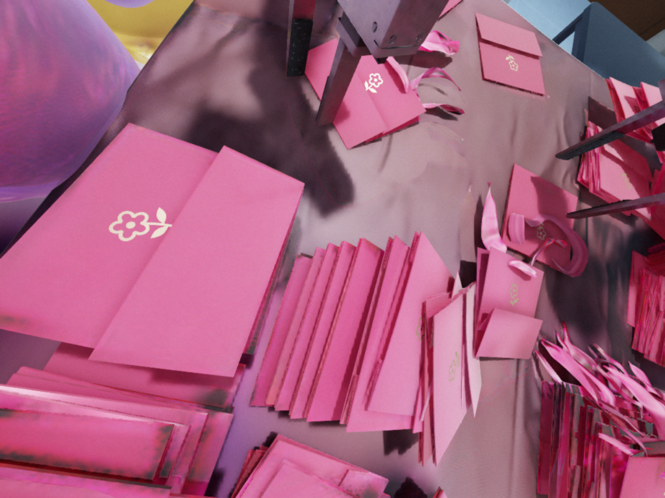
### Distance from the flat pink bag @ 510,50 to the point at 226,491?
roughly 73.9 cm

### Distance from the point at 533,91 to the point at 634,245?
roughly 33.8 cm

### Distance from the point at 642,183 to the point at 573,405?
roughly 43.0 cm

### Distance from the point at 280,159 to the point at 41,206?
roughly 22.3 cm

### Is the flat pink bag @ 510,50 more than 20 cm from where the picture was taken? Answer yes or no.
yes

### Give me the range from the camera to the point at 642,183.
roughly 36.6 cm

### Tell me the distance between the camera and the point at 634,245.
roughly 36.9 cm

